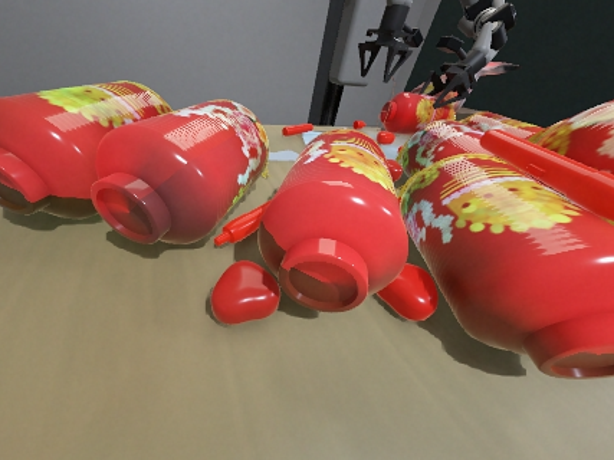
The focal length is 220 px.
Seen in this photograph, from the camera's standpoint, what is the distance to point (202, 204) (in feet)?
0.524

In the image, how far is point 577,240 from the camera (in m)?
0.141

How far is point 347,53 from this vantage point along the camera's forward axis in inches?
32.95

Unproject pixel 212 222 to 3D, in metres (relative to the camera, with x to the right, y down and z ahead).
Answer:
(-0.082, -0.006, 0.176)

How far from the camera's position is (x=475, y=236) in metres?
0.173

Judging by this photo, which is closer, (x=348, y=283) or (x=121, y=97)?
(x=348, y=283)

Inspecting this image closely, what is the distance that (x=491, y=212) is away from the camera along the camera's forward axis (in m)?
0.176

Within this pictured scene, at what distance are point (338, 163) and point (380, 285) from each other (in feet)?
0.299

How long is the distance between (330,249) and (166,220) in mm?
124

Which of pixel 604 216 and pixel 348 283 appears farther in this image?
pixel 604 216

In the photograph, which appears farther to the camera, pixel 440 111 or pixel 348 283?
pixel 440 111

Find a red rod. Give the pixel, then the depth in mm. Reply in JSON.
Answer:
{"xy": [591, 190], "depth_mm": 165}

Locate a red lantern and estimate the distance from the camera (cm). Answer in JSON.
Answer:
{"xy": [342, 210], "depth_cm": 12.9}

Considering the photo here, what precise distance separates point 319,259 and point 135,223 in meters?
0.146

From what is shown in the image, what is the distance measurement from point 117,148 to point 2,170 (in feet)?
0.282

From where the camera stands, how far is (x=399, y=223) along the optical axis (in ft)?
0.450

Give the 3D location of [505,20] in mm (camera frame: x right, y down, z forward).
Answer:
(499, -536, 623)

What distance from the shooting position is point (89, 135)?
165mm

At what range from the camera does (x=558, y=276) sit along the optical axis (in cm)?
13.5
